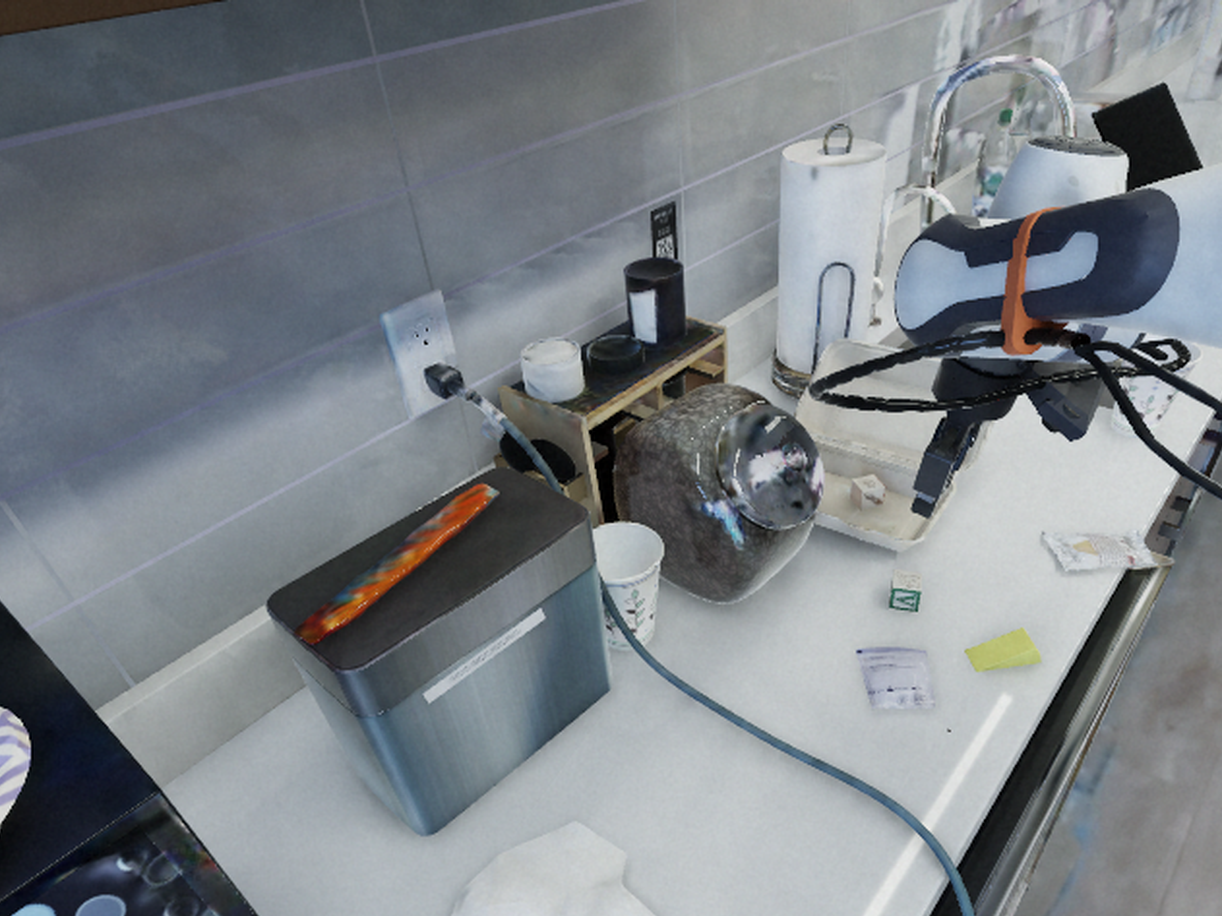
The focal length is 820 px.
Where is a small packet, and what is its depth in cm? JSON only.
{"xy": [897, 667], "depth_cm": 81.4}
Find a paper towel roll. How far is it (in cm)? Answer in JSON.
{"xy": [825, 289], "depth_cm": 113.0}
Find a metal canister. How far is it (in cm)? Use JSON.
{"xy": [405, 690], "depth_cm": 60.9}
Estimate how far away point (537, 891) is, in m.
0.647
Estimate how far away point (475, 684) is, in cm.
66.4
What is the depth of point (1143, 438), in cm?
38.4
